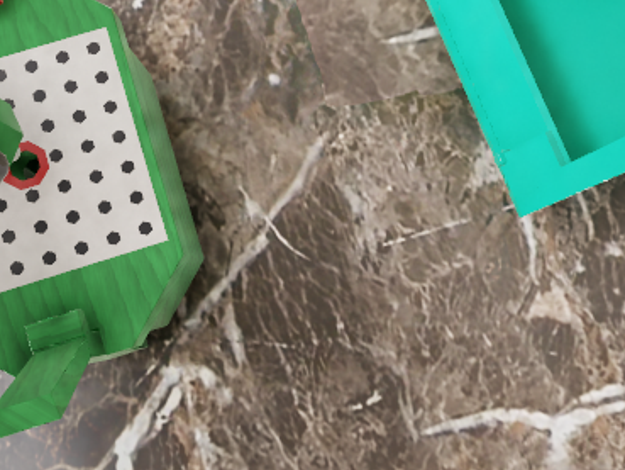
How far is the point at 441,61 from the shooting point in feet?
0.717

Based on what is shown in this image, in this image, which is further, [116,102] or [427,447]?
[427,447]

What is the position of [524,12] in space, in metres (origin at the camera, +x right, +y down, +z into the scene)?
(0.076, -0.080, 0.217)

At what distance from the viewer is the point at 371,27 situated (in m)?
0.221

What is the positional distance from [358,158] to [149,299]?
0.287 feet

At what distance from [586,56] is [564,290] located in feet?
0.274

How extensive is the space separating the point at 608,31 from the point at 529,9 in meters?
0.030

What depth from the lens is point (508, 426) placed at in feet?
0.662

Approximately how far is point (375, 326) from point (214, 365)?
5.6 cm

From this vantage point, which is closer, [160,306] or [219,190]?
[160,306]

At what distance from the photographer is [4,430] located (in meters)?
0.137

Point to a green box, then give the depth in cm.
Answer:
(46, 374), 14.7 cm

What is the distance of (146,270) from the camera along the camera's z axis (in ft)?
0.560

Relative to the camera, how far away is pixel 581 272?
0.207 metres

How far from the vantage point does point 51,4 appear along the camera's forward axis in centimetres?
18.1

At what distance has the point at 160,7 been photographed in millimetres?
225

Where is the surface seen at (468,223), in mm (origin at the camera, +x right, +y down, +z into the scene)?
(54, -4, 211)

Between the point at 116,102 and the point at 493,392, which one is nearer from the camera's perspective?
the point at 116,102
